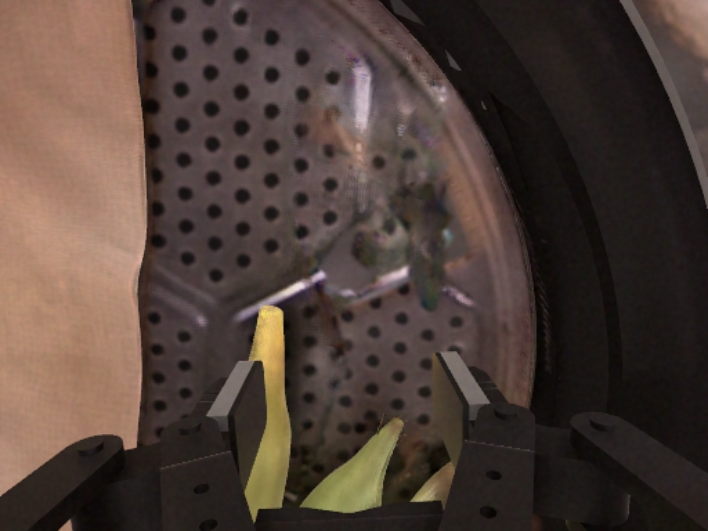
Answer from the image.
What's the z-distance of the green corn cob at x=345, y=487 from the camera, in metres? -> ~0.246 m.
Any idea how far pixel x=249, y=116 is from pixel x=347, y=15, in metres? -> ~0.066 m.
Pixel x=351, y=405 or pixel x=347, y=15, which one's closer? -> Pixel x=347, y=15.
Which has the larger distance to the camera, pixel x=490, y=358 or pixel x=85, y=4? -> Pixel x=490, y=358.
